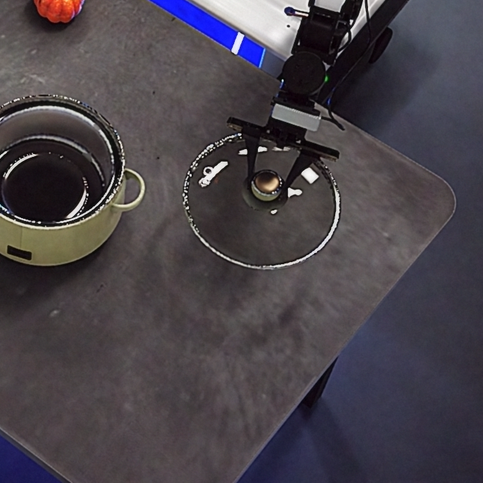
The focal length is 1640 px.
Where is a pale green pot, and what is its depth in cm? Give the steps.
Position in the image: (40, 195)
Edges: (10, 101), (83, 257)
Span in the image = sqrt((83 - 10)^2 + (257 - 101)^2) = 172 px
True span: about 26.5 cm
Depth = focal length * true span / span in the image = 1640 * 26.5 / 172 = 252.7 cm
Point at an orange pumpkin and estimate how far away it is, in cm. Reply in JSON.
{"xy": [58, 6], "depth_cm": 274.0}
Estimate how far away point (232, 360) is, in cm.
246.1
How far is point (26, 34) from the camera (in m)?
2.768
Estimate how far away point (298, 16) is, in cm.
279.0
